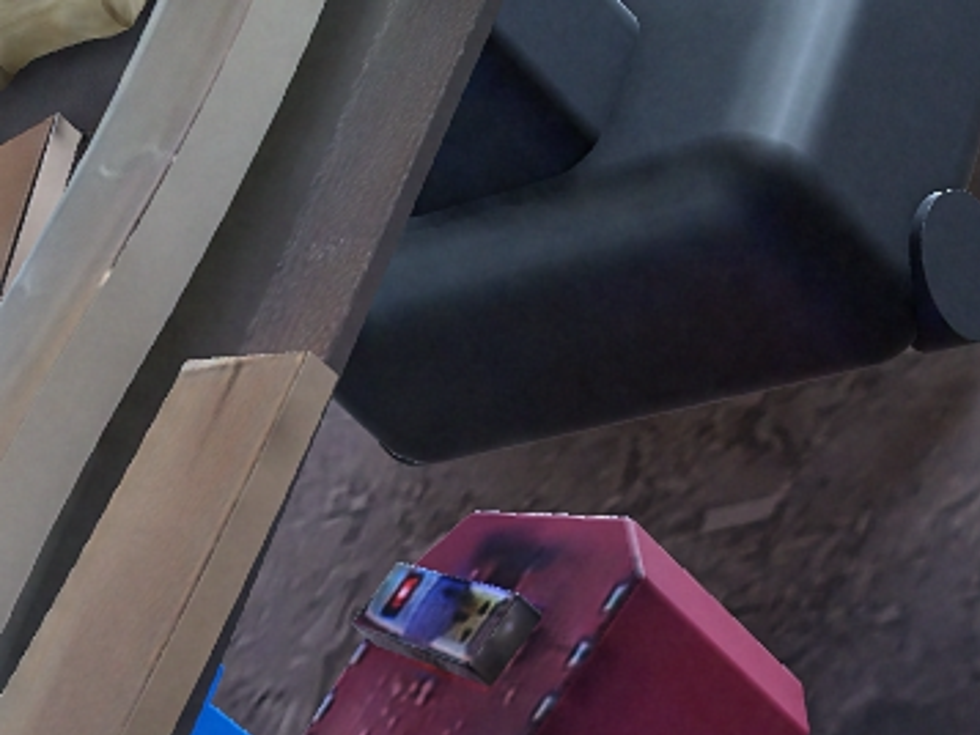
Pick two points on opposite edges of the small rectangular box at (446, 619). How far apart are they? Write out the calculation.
Physical span ≈ 5.4 cm
Edges: (431, 664), (462, 578)
Apparent span = √((462 - 431)² + (664 - 578)²) = 91 px
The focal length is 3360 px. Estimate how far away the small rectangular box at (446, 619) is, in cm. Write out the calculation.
Depth = focal length · physical span / apparent span = 3360 · 5.4 / 91 = 199.4 cm
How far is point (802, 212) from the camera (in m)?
2.051
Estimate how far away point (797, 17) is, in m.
2.096
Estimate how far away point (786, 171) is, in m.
2.041
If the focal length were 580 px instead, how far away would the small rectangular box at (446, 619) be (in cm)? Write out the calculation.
Depth = focal length · physical span / apparent span = 580 · 5.4 / 91 = 34.4 cm
